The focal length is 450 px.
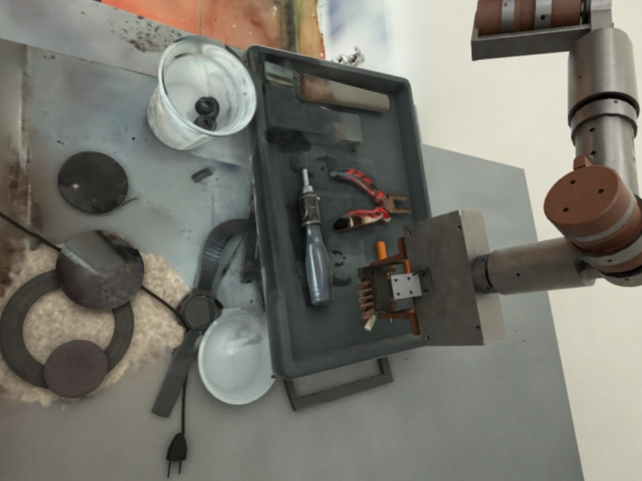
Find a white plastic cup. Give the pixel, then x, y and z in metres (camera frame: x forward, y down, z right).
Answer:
[248,373], at (0.588, 0.174, -0.094)

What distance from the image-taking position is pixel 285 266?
23.04 inches

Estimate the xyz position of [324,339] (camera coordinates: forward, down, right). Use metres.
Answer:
(0.603, 0.133, 0.005)

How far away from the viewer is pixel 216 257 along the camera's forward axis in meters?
0.57

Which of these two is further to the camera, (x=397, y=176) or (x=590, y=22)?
(x=397, y=176)

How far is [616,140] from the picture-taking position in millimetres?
379

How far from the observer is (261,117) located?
1.869 ft

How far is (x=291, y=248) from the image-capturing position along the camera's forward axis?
59.6 cm

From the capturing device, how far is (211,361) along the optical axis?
1.839ft

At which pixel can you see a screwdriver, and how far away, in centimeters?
(319, 294), 57.6 centimeters

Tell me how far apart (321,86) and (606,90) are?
1.207ft

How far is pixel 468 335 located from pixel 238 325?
11.33 inches

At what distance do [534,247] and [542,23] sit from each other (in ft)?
0.88

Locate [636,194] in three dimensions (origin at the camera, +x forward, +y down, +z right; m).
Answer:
(0.350, -0.036, 0.245)

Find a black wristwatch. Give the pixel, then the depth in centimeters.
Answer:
(199, 307), 55.3 centimeters

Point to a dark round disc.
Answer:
[115,265]

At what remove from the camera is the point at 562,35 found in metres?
0.49

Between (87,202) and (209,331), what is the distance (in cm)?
20.0

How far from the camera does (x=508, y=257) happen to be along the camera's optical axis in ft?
1.45

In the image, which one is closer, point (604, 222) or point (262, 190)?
point (604, 222)

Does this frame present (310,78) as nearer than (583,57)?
No
